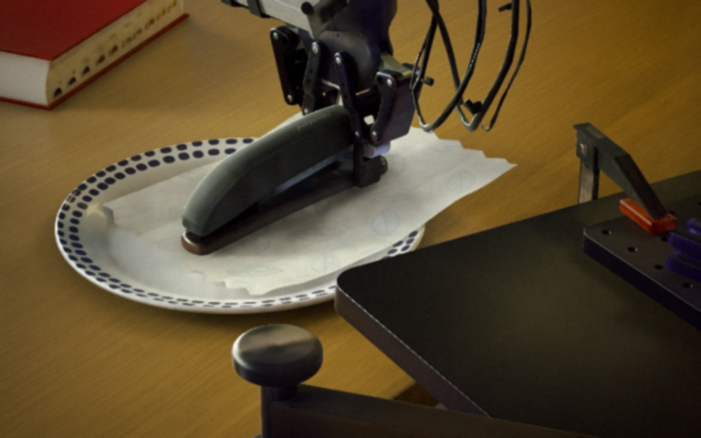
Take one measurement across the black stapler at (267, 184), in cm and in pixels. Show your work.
Actual span ≈ 6.0 cm
Edges: (249, 144), (283, 218)
Span in the image = √((283 - 249)² + (218 - 144)²) = 81 px
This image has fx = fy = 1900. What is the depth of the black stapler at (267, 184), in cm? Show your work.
Depth = focal length · actual span / span in the image = 1900 · 6.0 / 81 = 140.7 cm
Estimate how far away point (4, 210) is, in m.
1.41
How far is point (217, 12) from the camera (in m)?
1.76
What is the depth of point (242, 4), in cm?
129.2
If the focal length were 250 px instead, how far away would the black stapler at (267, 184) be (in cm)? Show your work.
Depth = focal length · actual span / span in the image = 250 · 6.0 / 81 = 18.5 cm
